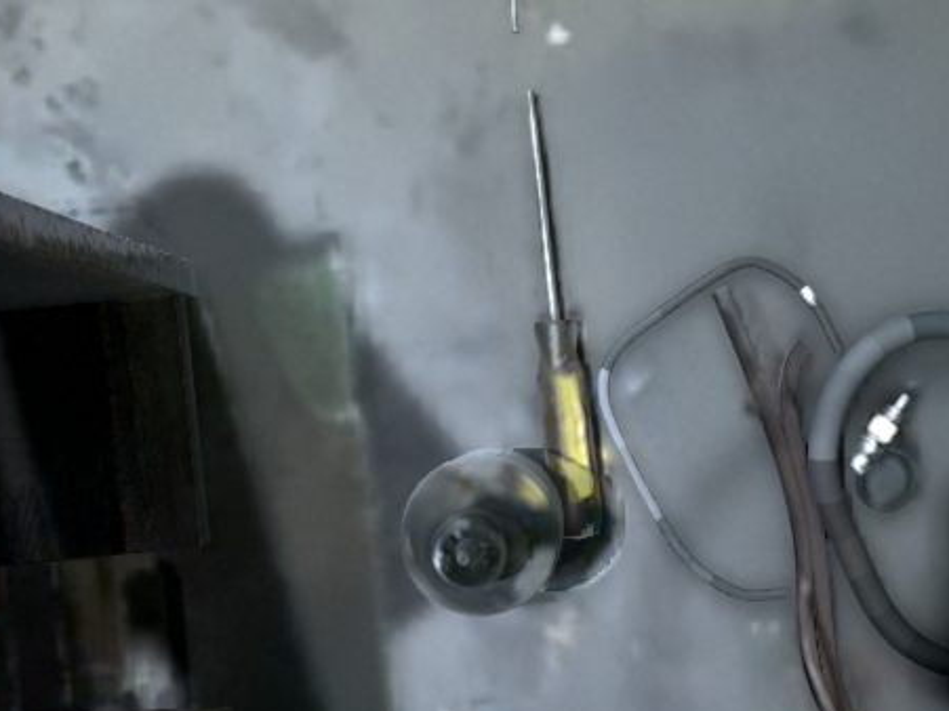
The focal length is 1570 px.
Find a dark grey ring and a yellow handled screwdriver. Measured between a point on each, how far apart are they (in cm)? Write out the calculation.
Dark grey ring: pixel (889, 478), depth ≈ 69.0 cm
Yellow handled screwdriver: pixel (567, 388), depth ≈ 67.0 cm
Gap across the image ≈ 14.6 cm
Depth gap = 69.0 − 67.0 = 2.0 cm
Total distance = √(gap across the image² + depth gap²) = √(14.6² + 2.0²) = 14.7 cm
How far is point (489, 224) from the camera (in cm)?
69.1
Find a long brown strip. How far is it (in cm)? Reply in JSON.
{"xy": [798, 455], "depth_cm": 68.3}
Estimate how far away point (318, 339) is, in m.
0.688
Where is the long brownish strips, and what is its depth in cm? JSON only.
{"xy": [809, 634], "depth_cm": 68.3}
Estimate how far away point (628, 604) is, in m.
0.690
